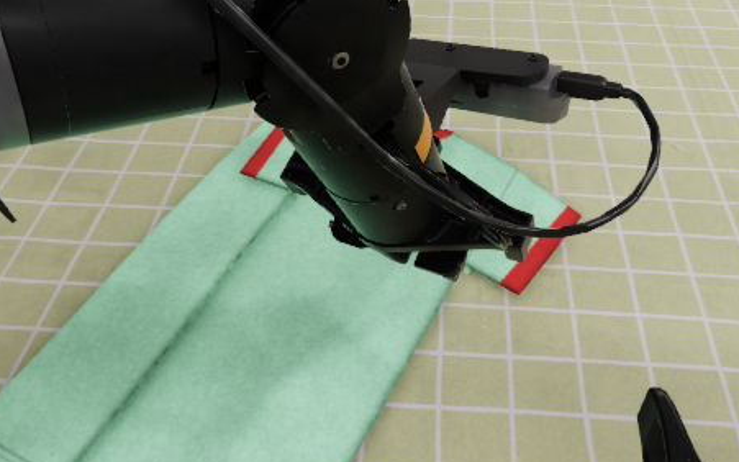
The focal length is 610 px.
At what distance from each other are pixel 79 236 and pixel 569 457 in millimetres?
398

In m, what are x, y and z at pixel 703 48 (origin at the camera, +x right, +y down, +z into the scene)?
(0.364, -0.199, 0.635)

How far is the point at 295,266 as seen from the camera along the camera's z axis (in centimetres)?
47.0

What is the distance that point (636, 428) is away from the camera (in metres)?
0.383

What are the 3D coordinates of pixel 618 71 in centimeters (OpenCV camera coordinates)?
(26.0, -16.6, 61.5)

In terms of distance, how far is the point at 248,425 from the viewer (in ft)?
1.295

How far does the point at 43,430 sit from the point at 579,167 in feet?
1.448

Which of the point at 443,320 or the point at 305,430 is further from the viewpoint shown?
the point at 443,320

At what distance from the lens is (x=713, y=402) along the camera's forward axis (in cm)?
39.0

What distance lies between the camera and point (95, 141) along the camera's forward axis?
578mm

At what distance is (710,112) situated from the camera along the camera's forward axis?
0.568 metres

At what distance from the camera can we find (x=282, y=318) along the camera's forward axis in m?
0.442

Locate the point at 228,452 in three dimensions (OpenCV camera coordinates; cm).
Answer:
(-8.4, 13.3, 38.5)

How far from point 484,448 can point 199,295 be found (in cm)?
22.2

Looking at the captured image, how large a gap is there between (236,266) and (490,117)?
27.5 centimetres

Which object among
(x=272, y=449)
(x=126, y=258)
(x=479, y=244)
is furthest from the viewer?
(x=126, y=258)

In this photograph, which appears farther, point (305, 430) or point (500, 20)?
point (500, 20)

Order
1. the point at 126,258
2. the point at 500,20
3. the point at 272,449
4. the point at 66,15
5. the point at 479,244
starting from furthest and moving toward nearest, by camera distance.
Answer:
1. the point at 500,20
2. the point at 126,258
3. the point at 272,449
4. the point at 479,244
5. the point at 66,15

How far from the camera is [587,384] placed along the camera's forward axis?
0.403 metres

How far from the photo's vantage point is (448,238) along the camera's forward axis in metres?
0.313

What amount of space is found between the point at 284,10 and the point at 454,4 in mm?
587

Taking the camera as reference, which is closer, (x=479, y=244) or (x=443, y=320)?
(x=479, y=244)

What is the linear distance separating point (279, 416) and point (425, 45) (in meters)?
0.243
